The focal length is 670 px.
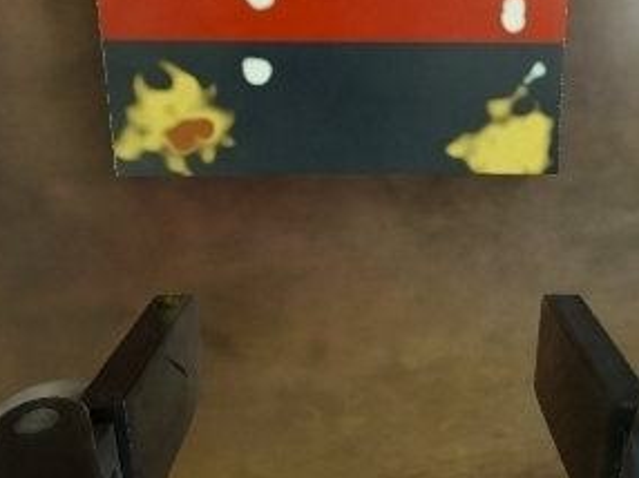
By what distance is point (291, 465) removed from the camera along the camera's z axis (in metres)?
0.22

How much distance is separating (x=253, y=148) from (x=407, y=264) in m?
0.07

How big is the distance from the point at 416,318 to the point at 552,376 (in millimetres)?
98

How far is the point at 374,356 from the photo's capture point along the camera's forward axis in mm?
212

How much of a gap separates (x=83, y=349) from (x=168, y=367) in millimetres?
115

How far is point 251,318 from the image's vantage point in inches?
8.18

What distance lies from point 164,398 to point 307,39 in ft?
0.29

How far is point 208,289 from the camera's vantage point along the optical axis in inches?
8.07

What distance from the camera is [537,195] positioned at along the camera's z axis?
196 millimetres

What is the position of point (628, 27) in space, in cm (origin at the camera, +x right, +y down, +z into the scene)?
(8.8, -6.0, 18.2)

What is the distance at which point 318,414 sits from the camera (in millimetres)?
218

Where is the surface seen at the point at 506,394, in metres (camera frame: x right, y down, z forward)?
(0.062, 0.051, 0.216)

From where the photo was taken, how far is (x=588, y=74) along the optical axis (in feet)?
0.61

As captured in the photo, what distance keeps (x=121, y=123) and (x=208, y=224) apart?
0.153ft

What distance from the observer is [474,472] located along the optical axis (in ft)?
0.74

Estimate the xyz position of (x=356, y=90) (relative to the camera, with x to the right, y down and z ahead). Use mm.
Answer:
(9, -35, 158)

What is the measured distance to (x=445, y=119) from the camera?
160 mm
